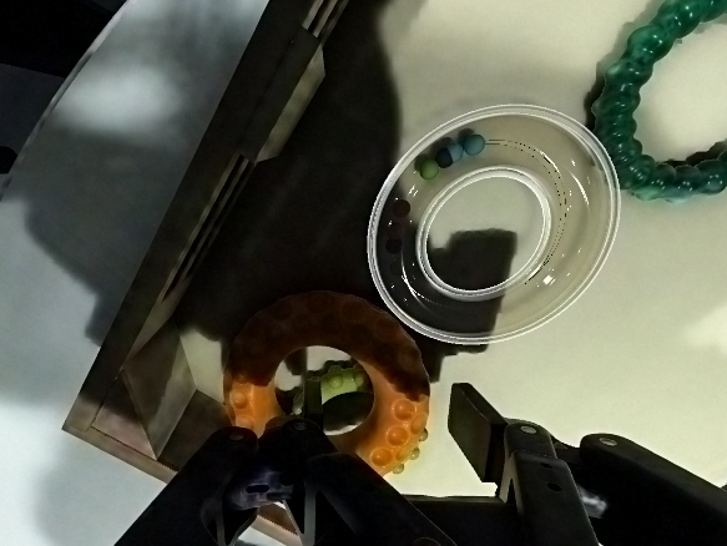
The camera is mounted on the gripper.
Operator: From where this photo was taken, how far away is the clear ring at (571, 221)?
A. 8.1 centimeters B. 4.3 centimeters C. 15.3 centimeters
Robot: C
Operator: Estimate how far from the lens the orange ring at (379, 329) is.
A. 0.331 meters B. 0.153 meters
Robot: B
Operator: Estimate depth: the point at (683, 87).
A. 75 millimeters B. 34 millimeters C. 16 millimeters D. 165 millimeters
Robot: D
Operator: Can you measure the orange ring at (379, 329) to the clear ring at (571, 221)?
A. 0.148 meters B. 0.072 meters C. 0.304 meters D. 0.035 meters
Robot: B
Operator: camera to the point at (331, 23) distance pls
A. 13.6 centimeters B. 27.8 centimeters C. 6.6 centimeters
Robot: A
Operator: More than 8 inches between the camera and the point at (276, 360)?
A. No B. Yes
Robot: A
